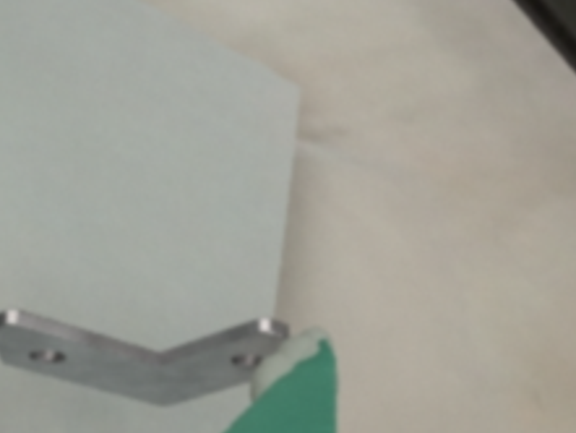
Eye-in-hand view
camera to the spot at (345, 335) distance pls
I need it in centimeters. It's roughly 28.2 centimeters from the lens.
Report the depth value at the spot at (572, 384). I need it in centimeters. The camera is 31.5 centimeters from the spot at (572, 384).
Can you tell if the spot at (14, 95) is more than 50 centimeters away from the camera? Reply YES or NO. NO
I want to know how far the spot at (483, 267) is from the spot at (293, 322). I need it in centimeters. Roughly 6.7 centimeters in a straight line.
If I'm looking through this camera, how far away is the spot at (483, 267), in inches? It's 12.8 inches away.
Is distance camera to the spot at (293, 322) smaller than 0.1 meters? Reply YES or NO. NO
